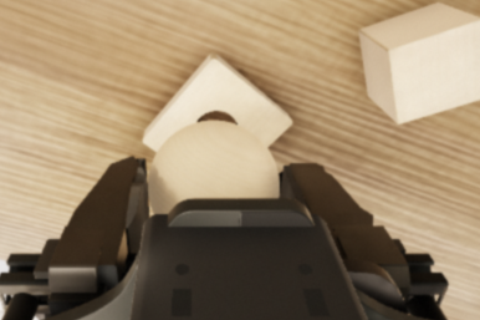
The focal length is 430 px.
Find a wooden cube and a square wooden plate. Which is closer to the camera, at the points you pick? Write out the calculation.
Wooden cube: at (406, 60), depth: about 14.3 cm
Square wooden plate: at (244, 105), depth: about 17.3 cm
Comparison: 14.3 < 17.3
Answer: wooden cube
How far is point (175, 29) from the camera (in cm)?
16.7
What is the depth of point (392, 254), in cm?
9.2
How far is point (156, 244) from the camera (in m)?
0.062
